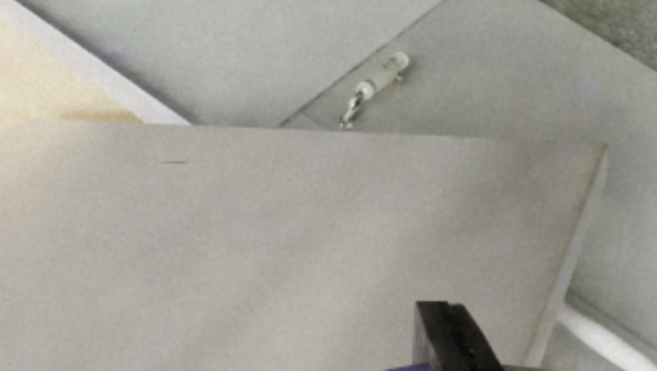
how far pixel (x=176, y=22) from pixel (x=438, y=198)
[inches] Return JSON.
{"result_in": 17.3}
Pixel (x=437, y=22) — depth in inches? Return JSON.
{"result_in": 36.6}
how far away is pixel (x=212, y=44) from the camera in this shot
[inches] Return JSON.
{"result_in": 26.9}
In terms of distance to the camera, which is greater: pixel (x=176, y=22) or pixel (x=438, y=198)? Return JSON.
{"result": "pixel (x=176, y=22)"}
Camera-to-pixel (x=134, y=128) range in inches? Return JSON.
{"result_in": 18.2}
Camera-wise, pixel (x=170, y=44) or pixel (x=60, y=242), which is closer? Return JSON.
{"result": "pixel (x=60, y=242)"}
